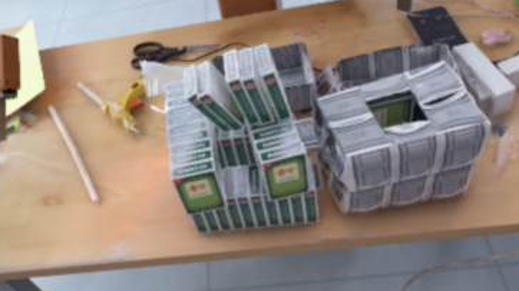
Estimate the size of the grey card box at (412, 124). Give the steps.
Actual size ≈ 19.9 cm
Endpoints: (324, 151), (477, 106)
Size in pixels = √((477 − 324)² + (151 − 106)²) = 159 px
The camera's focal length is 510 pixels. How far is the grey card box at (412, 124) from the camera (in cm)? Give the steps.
Distance = focal length × actual size / size in pixels = 510 × 19.9 / 159 = 63.8 cm
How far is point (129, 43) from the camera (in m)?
1.210
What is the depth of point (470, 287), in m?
1.386
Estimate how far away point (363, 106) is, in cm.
69.4
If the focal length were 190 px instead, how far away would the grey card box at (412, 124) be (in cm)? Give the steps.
Distance = focal length × actual size / size in pixels = 190 × 19.9 / 159 = 23.8 cm
